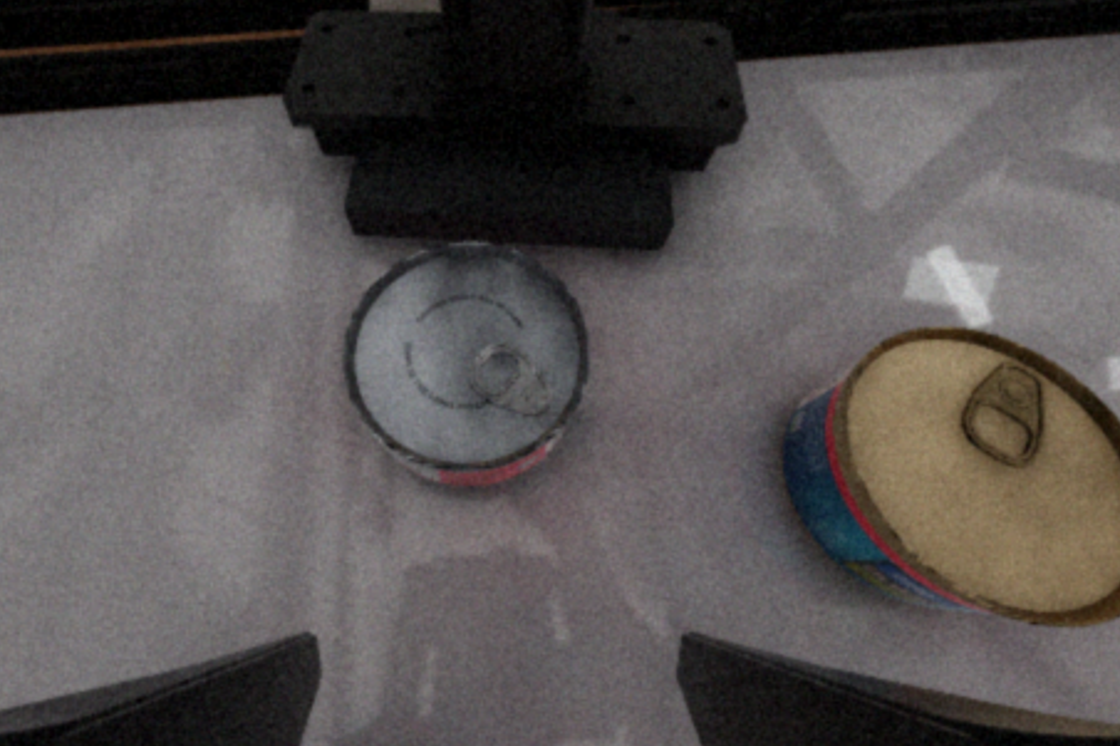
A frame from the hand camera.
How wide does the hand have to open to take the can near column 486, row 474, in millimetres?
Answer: 85 millimetres.
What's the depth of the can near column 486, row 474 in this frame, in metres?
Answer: 0.171 metres.
